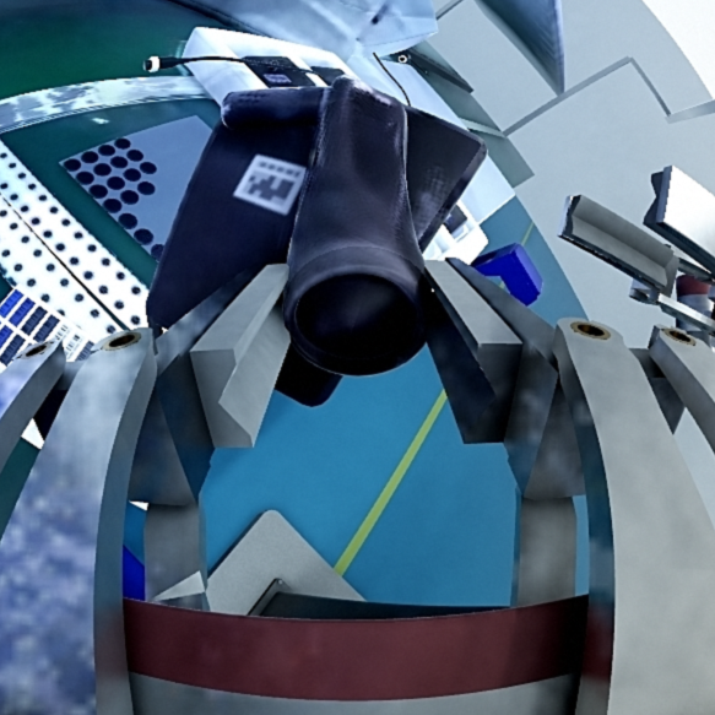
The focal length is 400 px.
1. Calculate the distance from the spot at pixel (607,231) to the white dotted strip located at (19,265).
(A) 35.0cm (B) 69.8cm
A
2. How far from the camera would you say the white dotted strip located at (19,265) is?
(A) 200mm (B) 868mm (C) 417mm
A
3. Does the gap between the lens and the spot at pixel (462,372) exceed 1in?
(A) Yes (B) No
A
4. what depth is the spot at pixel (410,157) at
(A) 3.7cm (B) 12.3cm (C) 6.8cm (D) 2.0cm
B
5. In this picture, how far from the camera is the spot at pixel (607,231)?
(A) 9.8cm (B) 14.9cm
B
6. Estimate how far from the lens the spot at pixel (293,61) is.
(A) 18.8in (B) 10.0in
A
